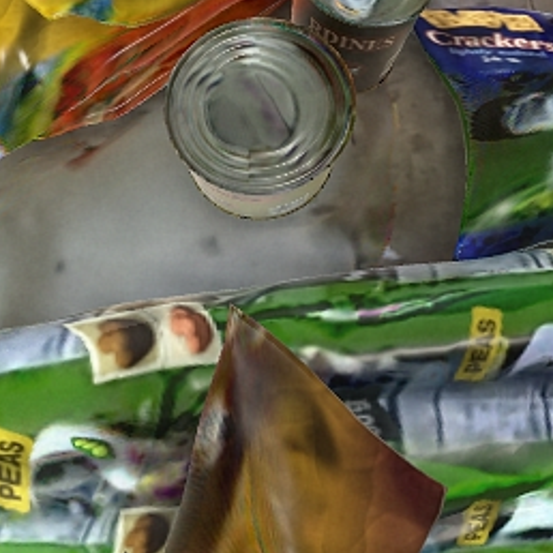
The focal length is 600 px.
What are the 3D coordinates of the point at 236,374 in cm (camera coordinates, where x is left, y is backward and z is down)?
(1.0, -14.3, 2.4)

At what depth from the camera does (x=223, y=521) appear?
13.7 centimetres

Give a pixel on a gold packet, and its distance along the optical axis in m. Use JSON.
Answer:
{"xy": [262, 498], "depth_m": 0.136}

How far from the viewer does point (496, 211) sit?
0.230 m

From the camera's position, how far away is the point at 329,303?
0.202m

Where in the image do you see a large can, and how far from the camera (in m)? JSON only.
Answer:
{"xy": [294, 88], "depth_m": 0.220}

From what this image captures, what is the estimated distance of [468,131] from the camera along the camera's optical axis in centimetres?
24.5

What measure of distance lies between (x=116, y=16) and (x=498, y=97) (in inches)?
6.32

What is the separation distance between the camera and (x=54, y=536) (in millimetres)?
191

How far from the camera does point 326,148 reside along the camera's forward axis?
22.0cm

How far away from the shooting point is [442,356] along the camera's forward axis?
19.5 centimetres

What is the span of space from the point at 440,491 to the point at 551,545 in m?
0.084

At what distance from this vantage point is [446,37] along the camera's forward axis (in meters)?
0.265

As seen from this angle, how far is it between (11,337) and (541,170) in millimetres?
219

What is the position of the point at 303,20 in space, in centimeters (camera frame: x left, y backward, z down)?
(-1.1, -23.2, -10.6)
